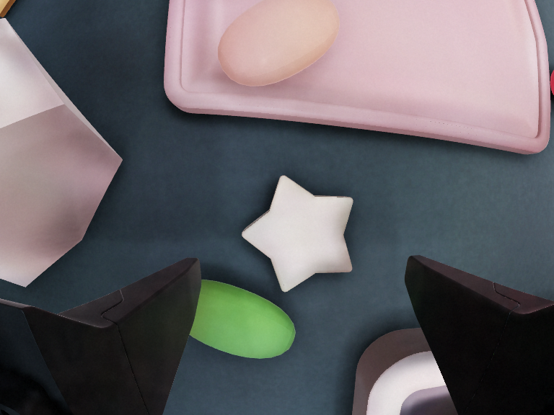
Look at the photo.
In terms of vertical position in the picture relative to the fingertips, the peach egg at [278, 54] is further up.
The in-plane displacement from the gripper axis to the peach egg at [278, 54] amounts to 0.9 centimeters to the left and 7.5 centimeters up.
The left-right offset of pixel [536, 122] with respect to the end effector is 14.4 centimeters to the right.
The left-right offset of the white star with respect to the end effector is 0.5 centimeters to the right.
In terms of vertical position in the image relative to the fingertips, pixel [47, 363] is further down.
